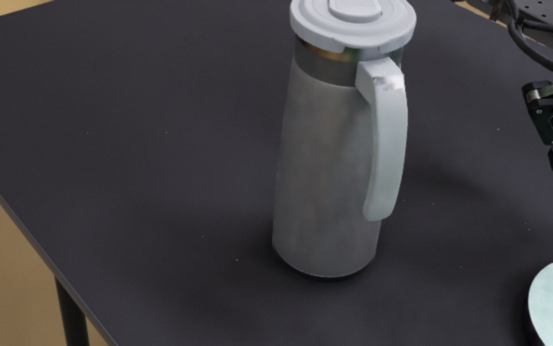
How far is the gray thermos jug at (354, 169) from me, looking through this camera? Report lengths in cm.
Approximately 50.8 centimeters.

Checking: how far is the point at (66, 107) from my camera right now? Report lengths in cm.
Approximately 76.7 centimeters.

Measure the straight-line distance from the gray thermos jug at (354, 169) to the point at (367, 180). Report lengths in cm.
Approximately 1.8 centimeters.

